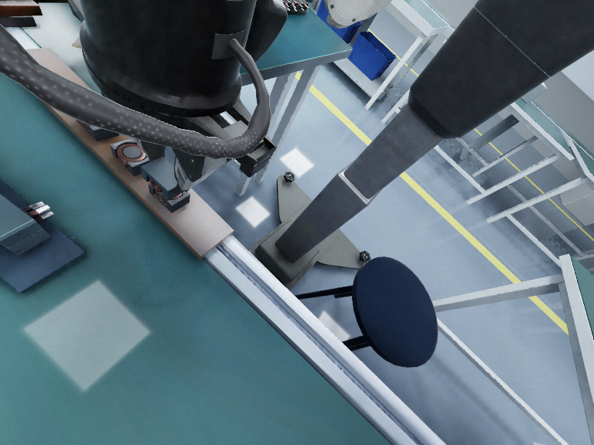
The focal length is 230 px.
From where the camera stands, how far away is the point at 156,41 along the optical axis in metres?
0.09

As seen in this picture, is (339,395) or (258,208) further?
(258,208)

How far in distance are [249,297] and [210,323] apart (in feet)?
0.14

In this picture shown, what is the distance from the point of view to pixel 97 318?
186mm

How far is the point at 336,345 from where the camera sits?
26.2 centimetres

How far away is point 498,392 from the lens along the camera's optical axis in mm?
1326

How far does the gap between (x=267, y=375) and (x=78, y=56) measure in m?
0.44

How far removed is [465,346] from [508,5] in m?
1.35

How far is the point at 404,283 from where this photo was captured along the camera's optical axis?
721 mm

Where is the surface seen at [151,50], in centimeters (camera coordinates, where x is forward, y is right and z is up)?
(9.5, -6.0, 7.1)

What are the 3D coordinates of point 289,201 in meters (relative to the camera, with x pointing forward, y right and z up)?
(1.249, -0.040, 0.116)

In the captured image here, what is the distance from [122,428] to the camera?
16.5 centimetres

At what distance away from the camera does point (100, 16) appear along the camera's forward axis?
90mm

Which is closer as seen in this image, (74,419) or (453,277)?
(74,419)

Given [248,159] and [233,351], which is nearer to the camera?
[248,159]

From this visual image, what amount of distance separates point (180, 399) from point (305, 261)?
845 mm

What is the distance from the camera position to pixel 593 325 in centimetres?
56.0
